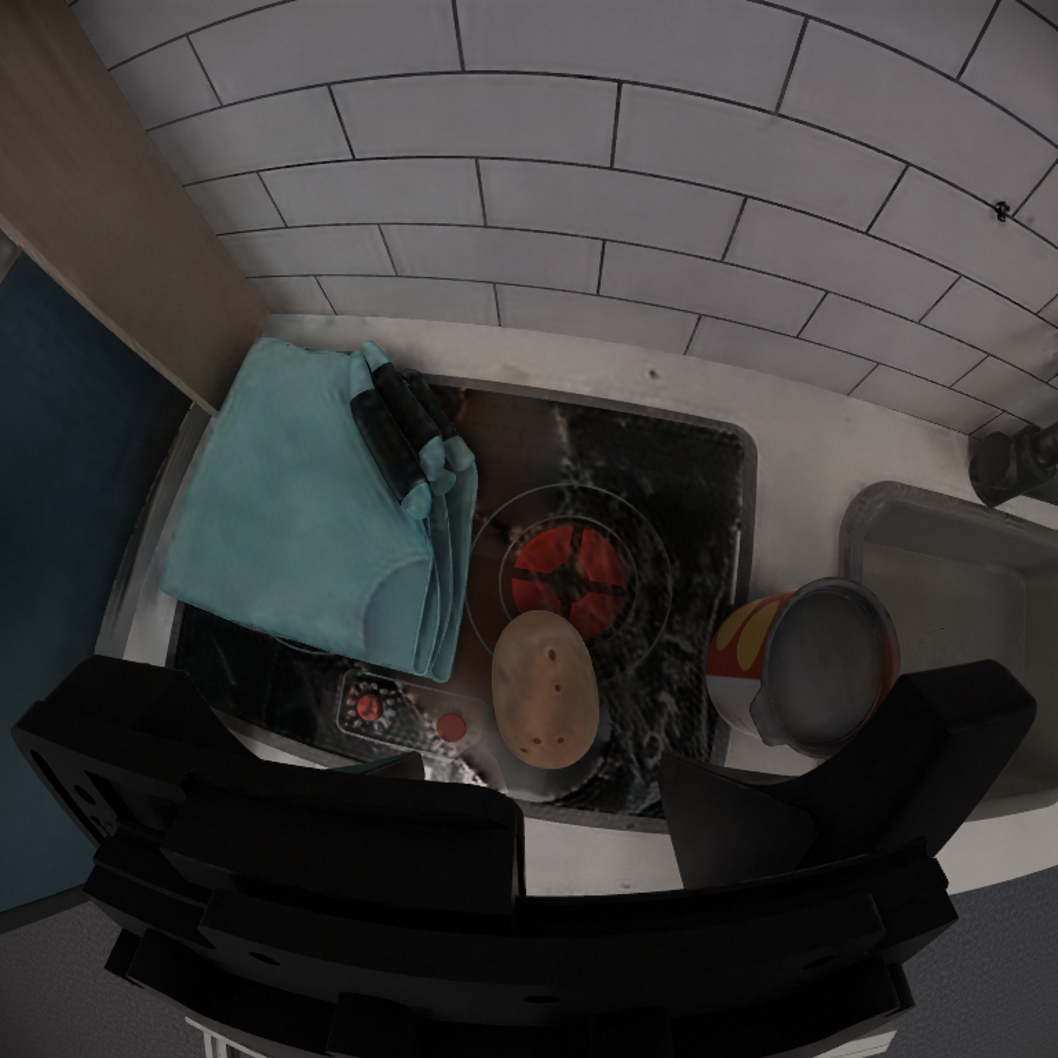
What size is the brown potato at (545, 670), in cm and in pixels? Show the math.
Physical size ≈ 6.1 cm
Edge pixels: (545, 610), (545, 768)
Size in the image = 768 - 610 = 158 px
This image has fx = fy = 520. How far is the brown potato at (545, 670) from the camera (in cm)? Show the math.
Distance = focal length × physical size / size in the image = 520 × 6.1 / 158 = 20.1 cm
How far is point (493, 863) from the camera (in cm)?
3.2
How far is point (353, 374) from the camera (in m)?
0.220
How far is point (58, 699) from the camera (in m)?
0.041
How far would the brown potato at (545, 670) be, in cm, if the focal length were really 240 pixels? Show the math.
Distance = focal length × physical size / size in the image = 240 × 6.1 / 158 = 9.3 cm
